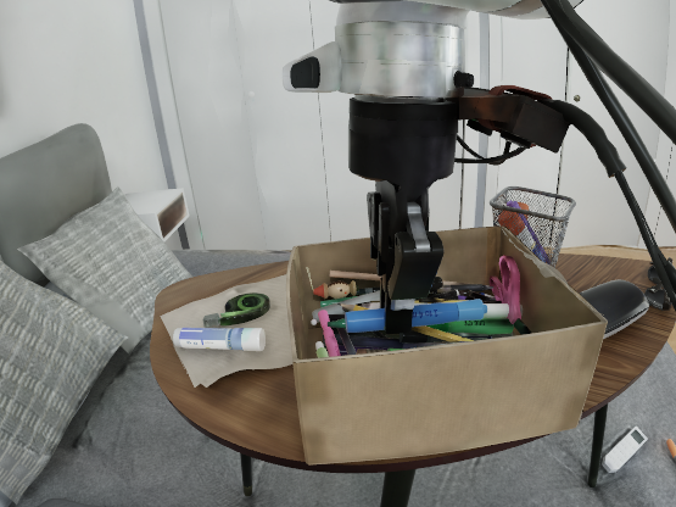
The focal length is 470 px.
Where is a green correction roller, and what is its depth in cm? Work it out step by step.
Pixel: (257, 305)
Endpoints: (220, 314), (270, 301)
Apparent size = sqrt((270 - 220)^2 + (314 - 301)^2) = 52 px
True size ≈ 6.3 cm
Depth = focal length * true size / apparent size = 470 * 6.3 / 52 = 56.9 cm
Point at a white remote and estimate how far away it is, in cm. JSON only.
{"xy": [614, 455], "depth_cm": 82.3}
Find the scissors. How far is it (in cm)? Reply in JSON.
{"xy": [513, 283], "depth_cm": 43.5}
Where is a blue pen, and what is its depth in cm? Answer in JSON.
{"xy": [436, 315], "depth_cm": 37.3}
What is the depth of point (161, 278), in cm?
135.8
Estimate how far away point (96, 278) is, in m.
1.210
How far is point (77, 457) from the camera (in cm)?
95.4
